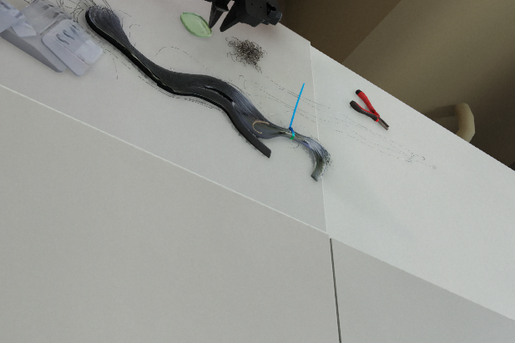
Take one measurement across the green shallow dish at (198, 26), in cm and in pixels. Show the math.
Physical span ≈ 7.1 cm
Endpoints: (181, 15), (211, 34)
Apparent span = √((211 - 181)² + (34 - 15)²) = 36 px
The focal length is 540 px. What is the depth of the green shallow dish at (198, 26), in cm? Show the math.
Distance from the camera = focal length · physical span / apparent span = 540 · 7.1 / 36 = 106.5 cm
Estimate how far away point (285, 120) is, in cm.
105.4
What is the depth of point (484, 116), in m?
2.55
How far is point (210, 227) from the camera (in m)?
0.76
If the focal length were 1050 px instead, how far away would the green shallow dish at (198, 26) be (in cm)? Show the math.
Distance from the camera = focal length · physical span / apparent span = 1050 · 7.1 / 36 = 207.1 cm
